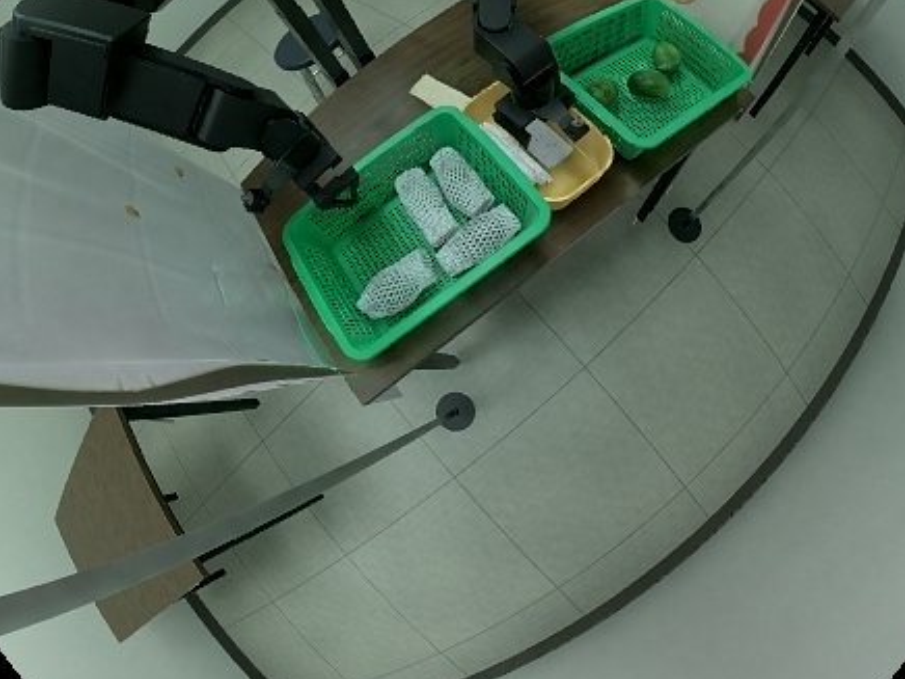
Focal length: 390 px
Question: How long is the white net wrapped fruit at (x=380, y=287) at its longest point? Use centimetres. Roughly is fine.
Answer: 13 cm

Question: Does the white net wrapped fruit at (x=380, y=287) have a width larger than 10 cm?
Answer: No

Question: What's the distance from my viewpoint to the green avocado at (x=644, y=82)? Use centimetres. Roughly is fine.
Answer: 53 cm

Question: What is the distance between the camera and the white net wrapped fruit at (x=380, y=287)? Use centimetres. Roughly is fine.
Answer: 56 cm

